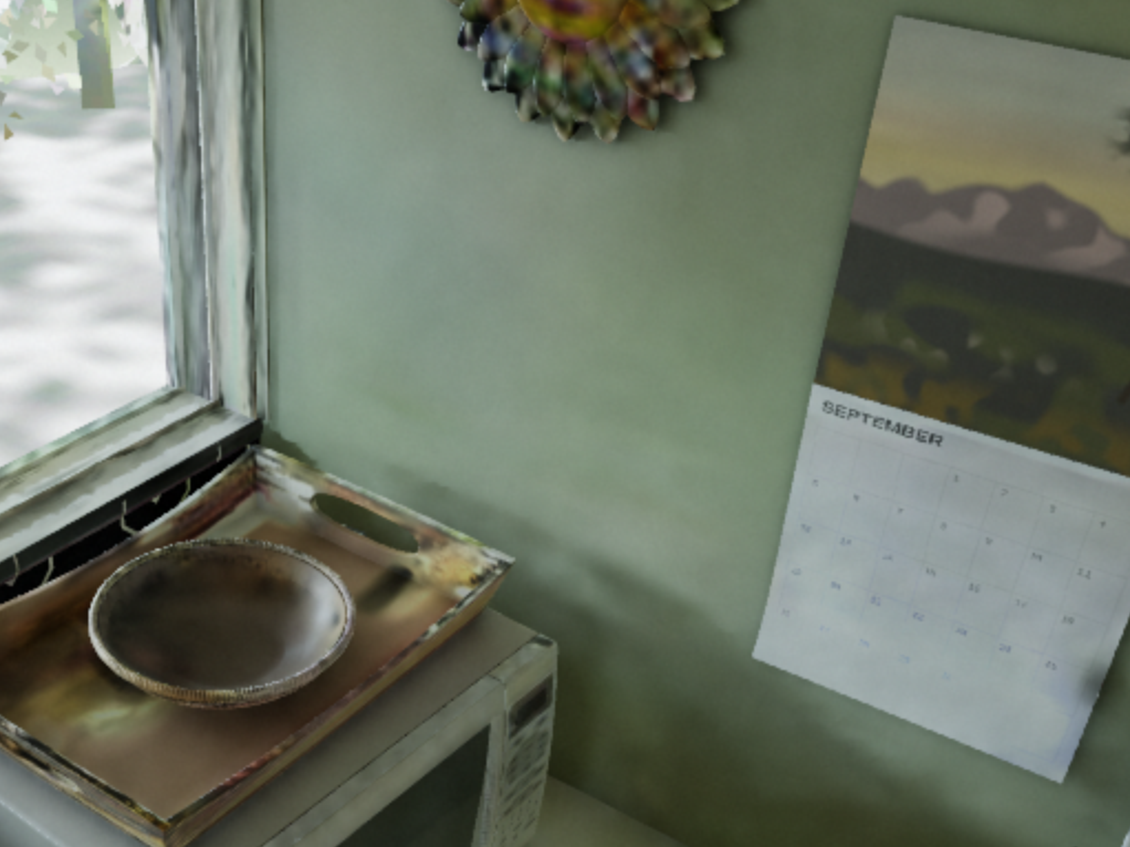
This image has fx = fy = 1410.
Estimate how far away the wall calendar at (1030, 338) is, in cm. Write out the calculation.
Real span: about 60.1 cm
Edge pixels: (942, 733), (1094, 53)
Span in pixels = sqrt((1094 - 942)^2 + (733 - 53)^2) = 697 px
Distance from the camera = focal length * real span / span in pixels = 1410 * 60.1 / 697 = 121.6 cm
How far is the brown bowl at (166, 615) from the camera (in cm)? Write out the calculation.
Real span: about 24.9 cm
Edge pixels: (89, 623), (355, 623)
Span in pixels = 355 - 89 = 266 px
Distance from the camera = focal length * real span / span in pixels = 1410 * 24.9 / 266 = 132.0 cm
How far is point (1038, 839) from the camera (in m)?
1.335
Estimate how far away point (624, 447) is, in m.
1.425
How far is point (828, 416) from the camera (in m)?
1.257
